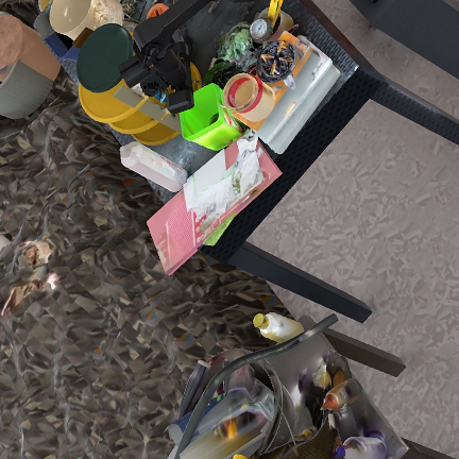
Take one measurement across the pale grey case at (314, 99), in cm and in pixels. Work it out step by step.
Physical span ~ 24.5 cm
Endpoints: (273, 150), (338, 70)
Apparent span = sqrt((338 - 273)**2 + (150 - 70)**2) = 103 px
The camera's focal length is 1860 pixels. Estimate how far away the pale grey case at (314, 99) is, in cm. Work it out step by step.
Depth = focal length * physical span / apparent span = 1860 * 24.5 / 103 = 442.4 cm
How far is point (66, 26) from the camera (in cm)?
480.3
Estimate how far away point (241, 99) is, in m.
4.43
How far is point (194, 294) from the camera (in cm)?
530.0
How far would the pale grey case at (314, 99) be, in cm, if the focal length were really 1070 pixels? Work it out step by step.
Depth = focal length * physical span / apparent span = 1070 * 24.5 / 103 = 254.5 cm
